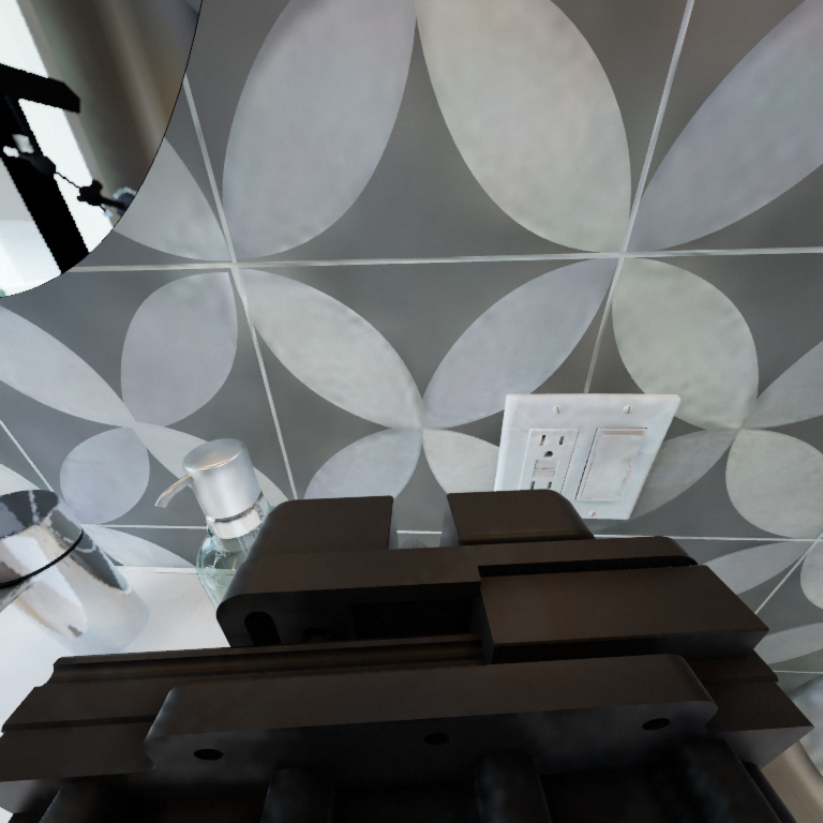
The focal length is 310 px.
Input: How much more must the gripper move forward for its fingers to be level with the white rocker light switch at [610, 457]?
[A] 4 cm
[B] 23 cm
[C] 13 cm
[D] 7 cm
Output: D
Input: Looking at the image, how far left or right of the fingertips is the chrome faucet at [91, 583]?
[A] 24 cm to the right
[B] 24 cm to the left
Output: B
Input: Looking at this frame, how far are the fingertips from the spot at pixel [160, 530]?
[A] 29 cm
[B] 58 cm
[C] 118 cm
[D] 14 cm
Output: A
Input: is the white rocker light switch at [610, 457] on the gripper's right side
[A] No
[B] Yes
Output: B
Input: Teleop check — nudging the hand 9 cm forward, would it still be short of the chrome faucet at [91, 583]?
[A] Yes
[B] No
Output: B
Input: Which horizontal and vertical shift centers the end effector on the spot at pixel [638, 352]?
[A] 15 cm to the right; 7 cm up
[B] 15 cm to the left; 7 cm up
[C] 15 cm to the right; 7 cm down
[D] 15 cm to the left; 7 cm down
Output: A
Input: What about the spot at pixel [64, 100], within 14 cm of the jaw tips?
[A] Yes
[B] No
Output: B
Input: What's the vertical misalignment between the gripper heading and the chrome faucet at [91, 583], seen in the wrist cam?
[A] 9 cm up
[B] 9 cm down
Output: B
